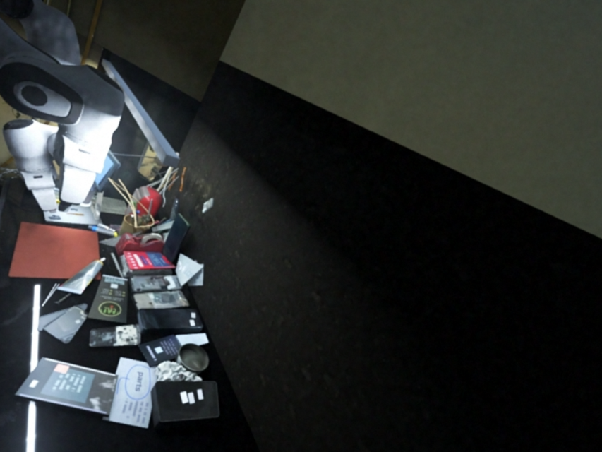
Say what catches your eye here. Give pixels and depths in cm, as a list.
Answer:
- silver glue tube [71,286]: 71.3 cm
- dark grey tub [199,359]: 76.3 cm
- red blue packet [157,260]: 96.0 cm
- crumpled tissue [169,369]: 66.3 cm
- orange mat [36,260]: 72.8 cm

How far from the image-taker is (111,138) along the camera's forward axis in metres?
1.062

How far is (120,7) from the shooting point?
34.33 inches

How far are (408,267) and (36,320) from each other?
88.2 cm

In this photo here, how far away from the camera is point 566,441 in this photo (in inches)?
13.85

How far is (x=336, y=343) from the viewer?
0.572m

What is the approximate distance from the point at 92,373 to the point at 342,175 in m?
0.750

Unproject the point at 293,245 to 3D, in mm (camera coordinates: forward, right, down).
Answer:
(697, -23, 54)

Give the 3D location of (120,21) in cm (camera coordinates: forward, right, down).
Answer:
(89.1, -64.9, -73.1)

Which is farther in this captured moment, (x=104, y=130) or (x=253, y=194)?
(x=253, y=194)

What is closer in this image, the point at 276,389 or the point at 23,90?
the point at 23,90

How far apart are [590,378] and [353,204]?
0.433 meters

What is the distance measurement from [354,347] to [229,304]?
1.460 ft

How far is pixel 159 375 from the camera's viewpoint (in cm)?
64.8

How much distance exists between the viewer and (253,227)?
2.666 feet

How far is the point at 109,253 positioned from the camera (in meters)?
0.909

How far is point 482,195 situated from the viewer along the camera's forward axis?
0.451m

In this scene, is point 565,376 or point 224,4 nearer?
point 565,376
